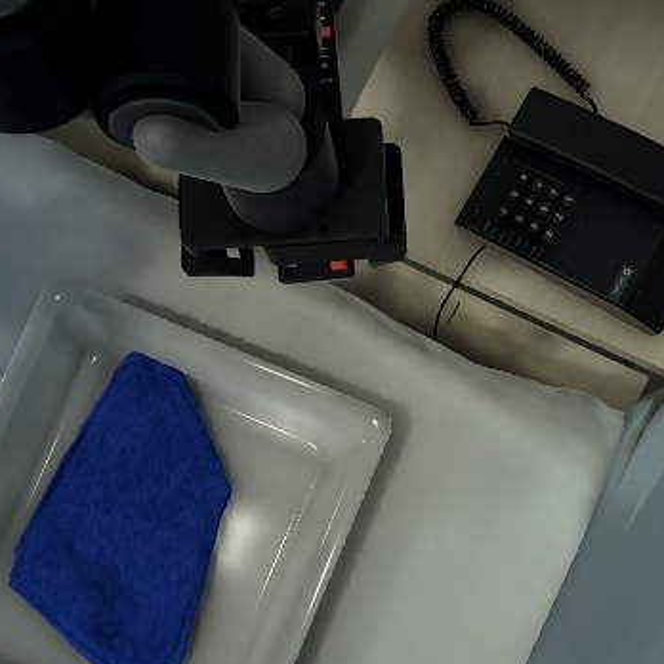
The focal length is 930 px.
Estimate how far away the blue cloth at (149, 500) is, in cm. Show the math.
Physical size ≈ 17.2 cm
Edge pixels: (75, 650), (197, 406)
Size in the image = √((197 - 75)² + (650 - 406)²) = 273 px
Distance = focal length · physical size / size in the image = 930 · 17.2 / 273 = 58.6 cm
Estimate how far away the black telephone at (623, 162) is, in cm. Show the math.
Physical size ≈ 4.8 cm
Edge pixels: (612, 185), (639, 133)
Size in the image = √((639 - 612)² + (185 - 133)²) = 59 px
Distance = focal length · physical size / size in the image = 930 · 4.8 / 59 = 75.7 cm
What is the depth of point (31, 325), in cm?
60.2
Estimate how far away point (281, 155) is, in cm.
39.7
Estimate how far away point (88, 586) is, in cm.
60.0
